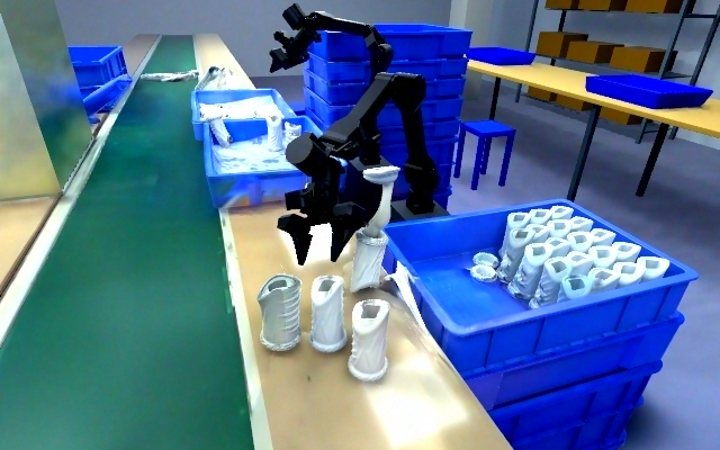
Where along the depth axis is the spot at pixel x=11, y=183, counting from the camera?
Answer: 1.21 m
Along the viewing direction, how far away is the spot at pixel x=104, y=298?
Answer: 0.86 m
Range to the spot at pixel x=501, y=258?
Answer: 1.14 m
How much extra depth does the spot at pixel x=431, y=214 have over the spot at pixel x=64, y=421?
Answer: 0.60 m
